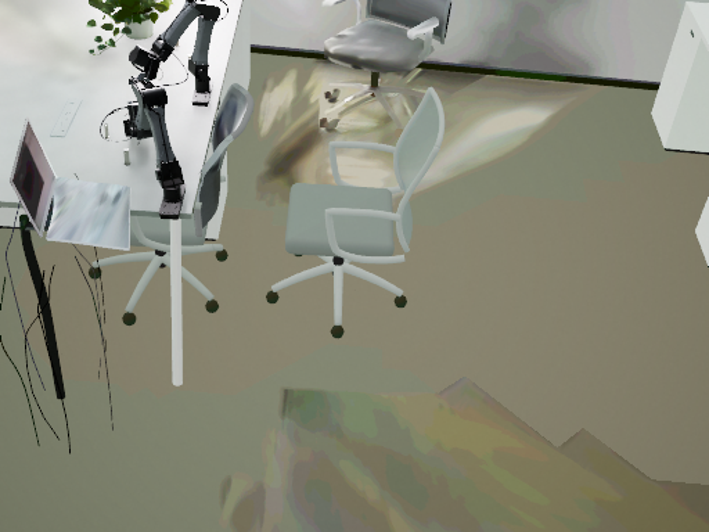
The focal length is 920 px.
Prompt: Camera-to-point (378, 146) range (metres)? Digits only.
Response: 3.97

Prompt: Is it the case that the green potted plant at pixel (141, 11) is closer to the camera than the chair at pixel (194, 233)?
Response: no

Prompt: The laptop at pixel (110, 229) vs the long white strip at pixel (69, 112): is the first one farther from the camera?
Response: no

